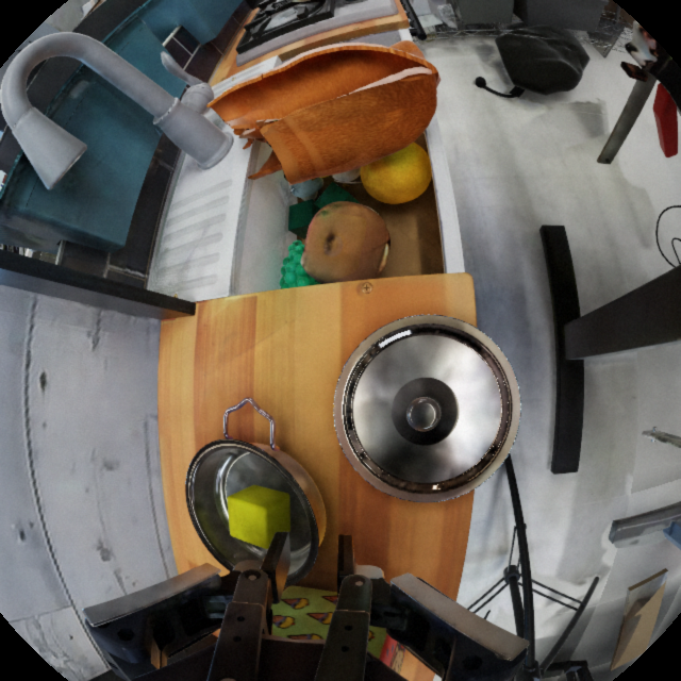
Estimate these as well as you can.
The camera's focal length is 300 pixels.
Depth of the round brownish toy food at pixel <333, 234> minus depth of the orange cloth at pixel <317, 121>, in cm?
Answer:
approximately 6.6cm
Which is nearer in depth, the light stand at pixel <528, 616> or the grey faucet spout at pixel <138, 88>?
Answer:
the grey faucet spout
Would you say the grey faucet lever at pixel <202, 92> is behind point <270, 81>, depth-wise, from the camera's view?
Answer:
yes
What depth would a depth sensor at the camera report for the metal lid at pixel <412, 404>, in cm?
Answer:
approximately 13.7cm
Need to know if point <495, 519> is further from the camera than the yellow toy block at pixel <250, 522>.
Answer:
yes
